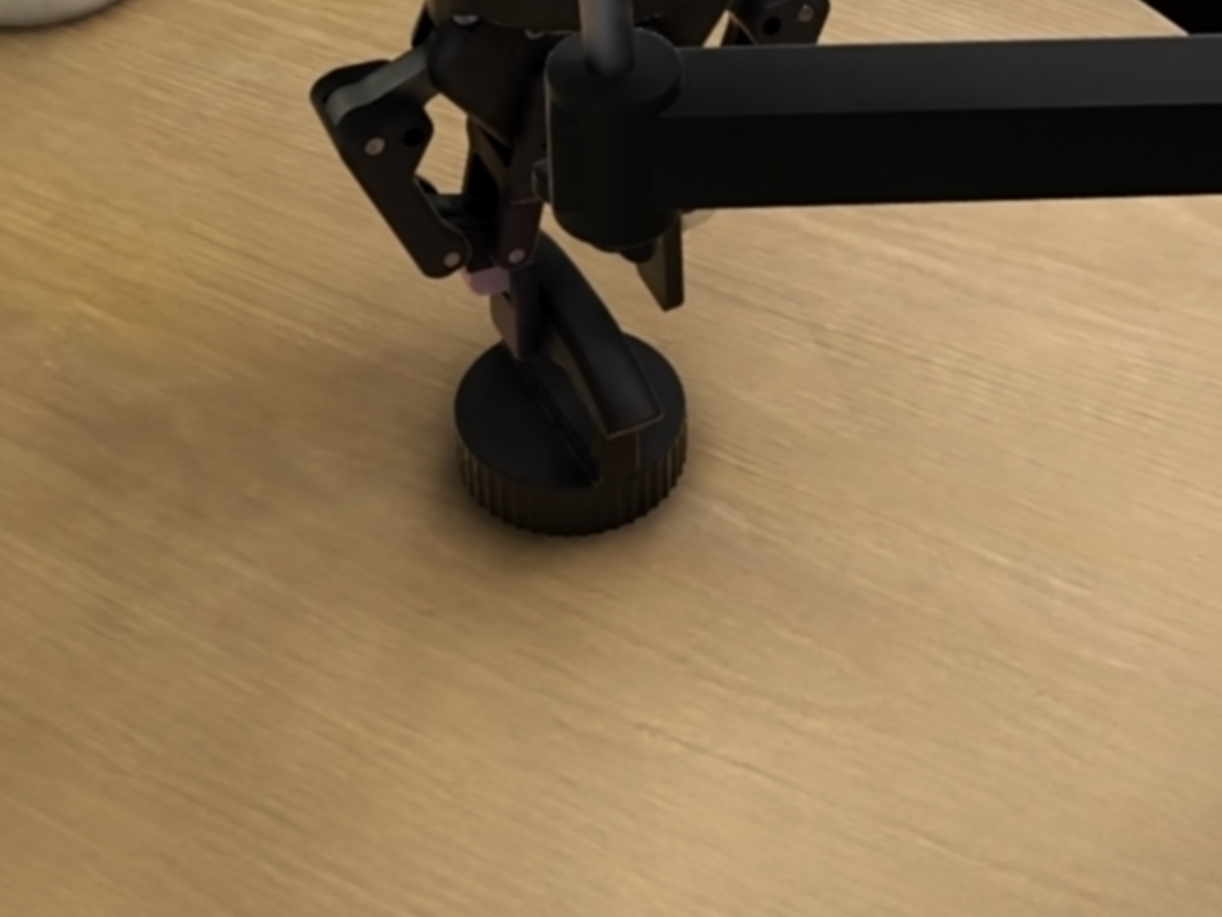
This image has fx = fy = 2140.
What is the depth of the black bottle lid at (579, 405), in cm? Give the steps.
Real size: about 7.0 cm
Edges: (480, 354), (686, 460)
Apparent size = sqrt((686 - 480)^2 + (460 - 354)^2) = 232 px
Depth = focal length * real size / apparent size = 2140 * 7.0 / 232 = 64.6 cm
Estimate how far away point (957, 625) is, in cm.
58.8
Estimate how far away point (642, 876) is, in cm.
52.9
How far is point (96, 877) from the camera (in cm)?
52.7
